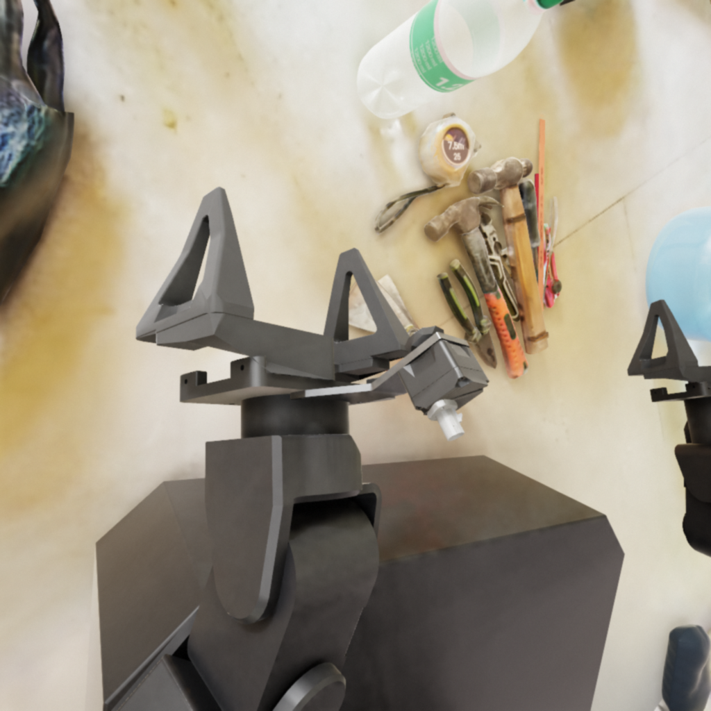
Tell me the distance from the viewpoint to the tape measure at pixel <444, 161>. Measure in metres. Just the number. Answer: 0.628
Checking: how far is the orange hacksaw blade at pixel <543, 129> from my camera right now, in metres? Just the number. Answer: 0.754
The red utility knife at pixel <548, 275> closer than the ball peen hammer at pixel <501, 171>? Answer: No.
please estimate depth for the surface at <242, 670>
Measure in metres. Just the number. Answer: 0.213
